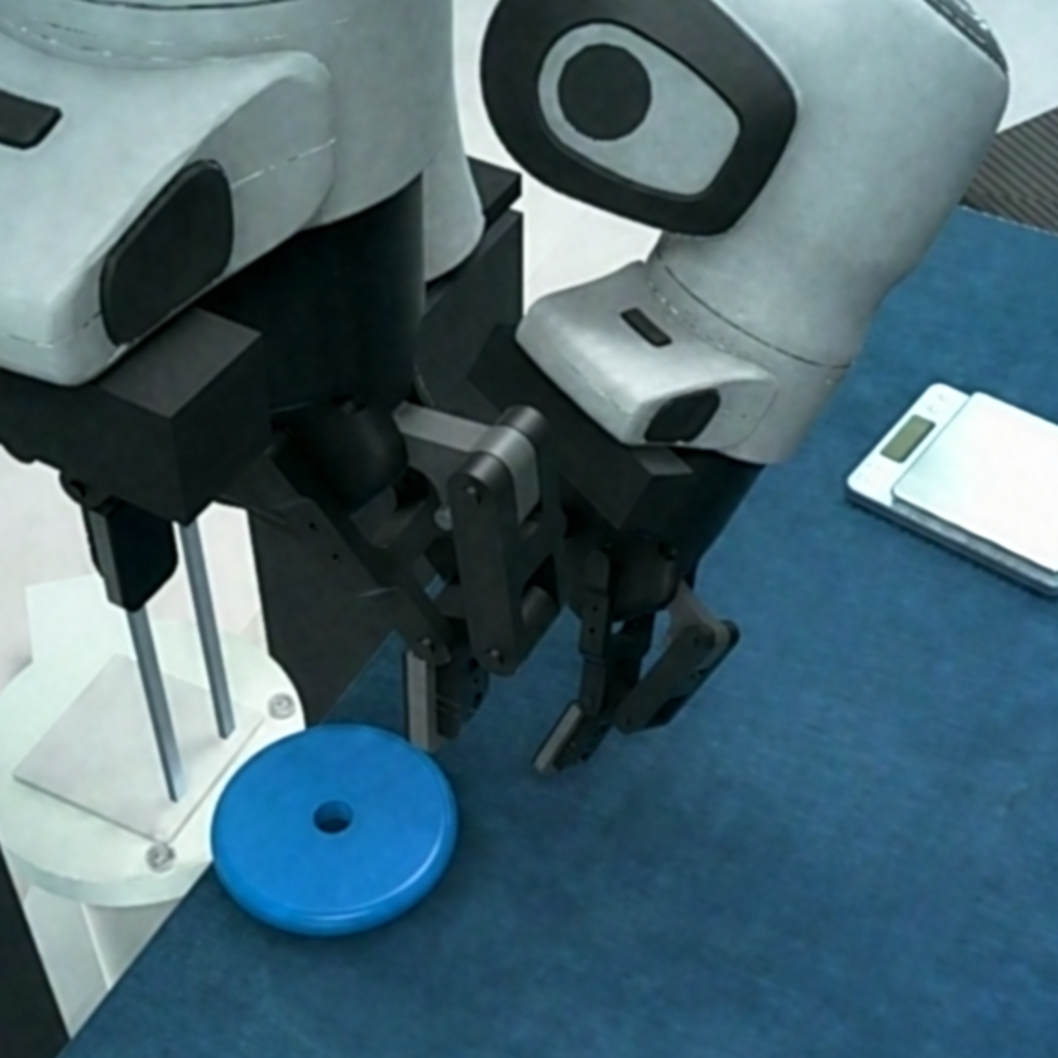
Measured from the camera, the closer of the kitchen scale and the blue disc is the blue disc.
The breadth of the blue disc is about 10.5 cm.
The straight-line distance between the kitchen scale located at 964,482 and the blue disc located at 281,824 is 39.3 cm.
